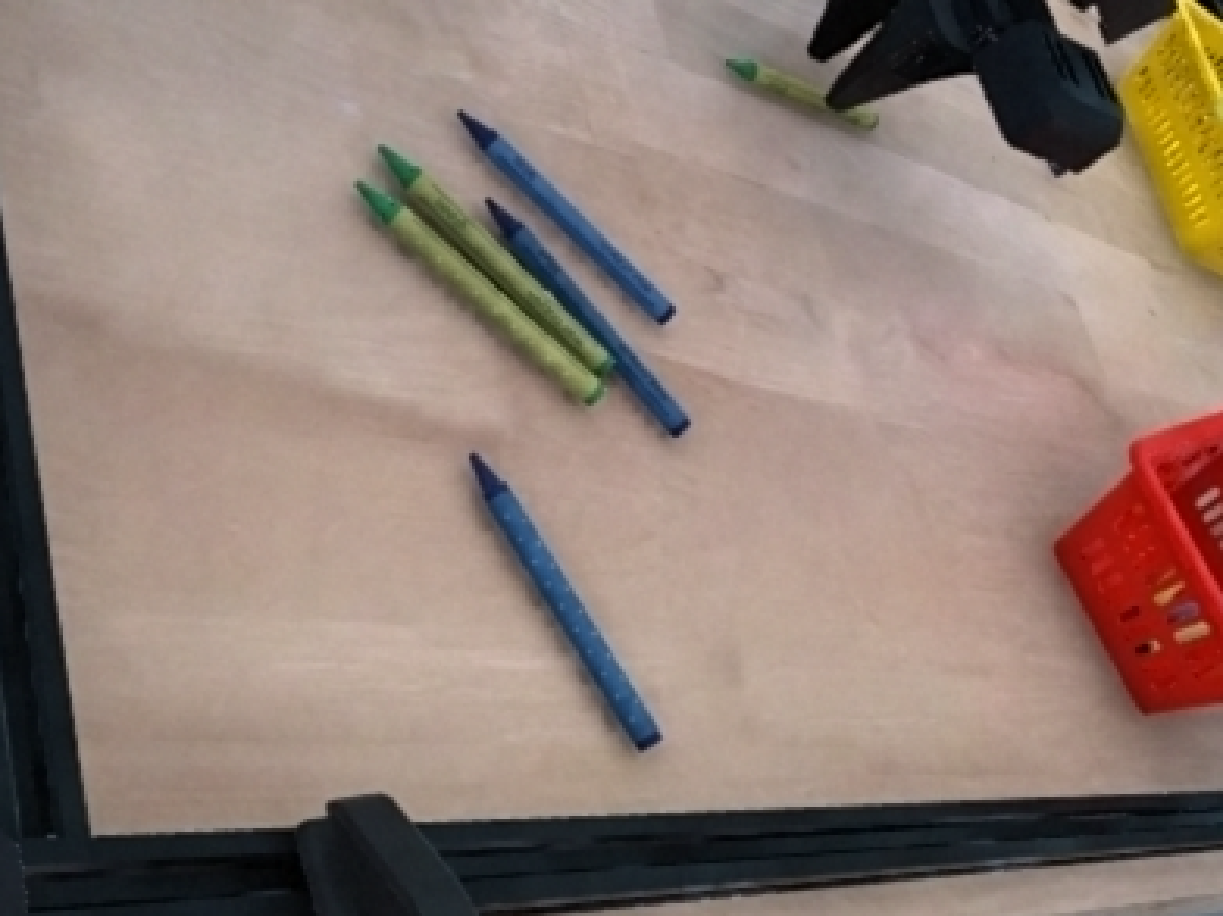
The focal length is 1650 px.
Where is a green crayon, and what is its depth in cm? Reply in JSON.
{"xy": [401, 220], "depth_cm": 45.9}
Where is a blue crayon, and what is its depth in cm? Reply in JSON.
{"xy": [548, 573], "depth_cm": 43.7}
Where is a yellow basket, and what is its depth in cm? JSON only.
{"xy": [1199, 179], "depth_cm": 91.1}
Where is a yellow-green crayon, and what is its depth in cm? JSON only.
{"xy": [758, 70], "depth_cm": 64.6}
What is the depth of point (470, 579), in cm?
42.6
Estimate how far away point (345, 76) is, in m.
0.481
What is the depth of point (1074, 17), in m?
0.971
